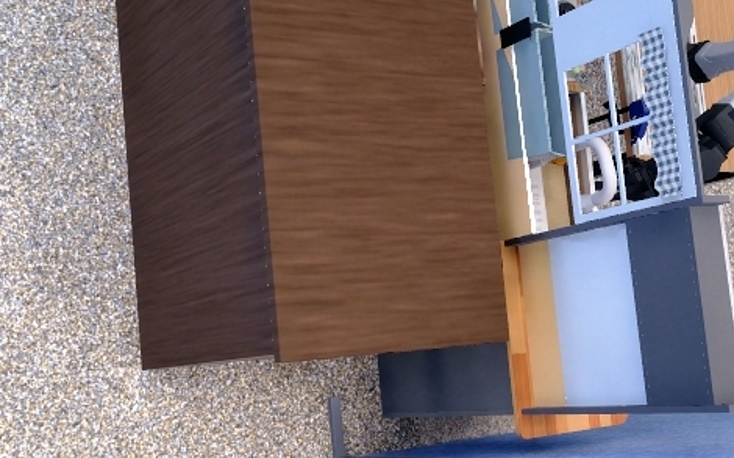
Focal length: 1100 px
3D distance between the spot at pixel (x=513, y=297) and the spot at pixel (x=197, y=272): 0.6 m
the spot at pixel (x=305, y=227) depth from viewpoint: 1.8 m
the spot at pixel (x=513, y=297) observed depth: 2.2 m
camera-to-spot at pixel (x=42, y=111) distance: 2.3 m
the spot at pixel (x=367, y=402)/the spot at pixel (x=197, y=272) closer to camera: the spot at pixel (x=197, y=272)
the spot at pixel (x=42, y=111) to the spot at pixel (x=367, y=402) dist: 1.0 m
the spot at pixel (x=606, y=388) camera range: 2.0 m
